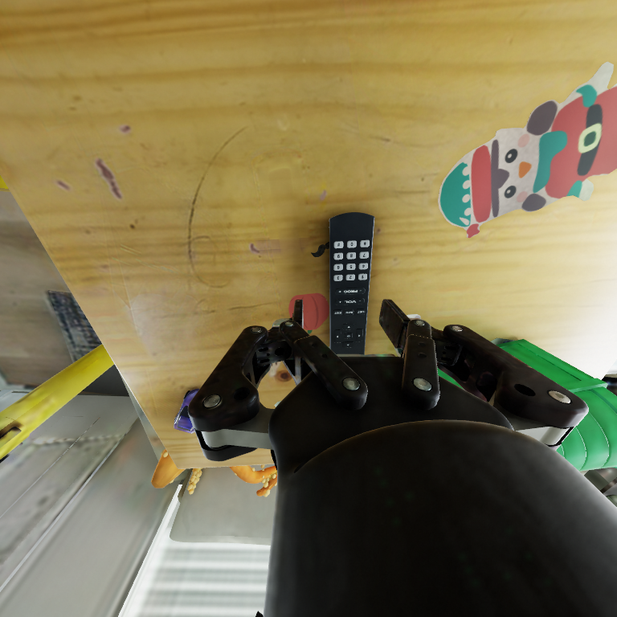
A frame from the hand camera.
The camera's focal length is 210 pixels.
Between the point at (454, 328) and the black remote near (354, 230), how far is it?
4.0 inches
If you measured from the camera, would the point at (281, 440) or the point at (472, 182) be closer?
The point at (281, 440)
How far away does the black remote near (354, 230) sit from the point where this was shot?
6.7 inches
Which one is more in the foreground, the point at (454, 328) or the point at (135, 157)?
The point at (454, 328)
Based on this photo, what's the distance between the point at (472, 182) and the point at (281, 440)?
8.9 inches
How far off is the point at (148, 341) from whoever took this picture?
9.2 inches
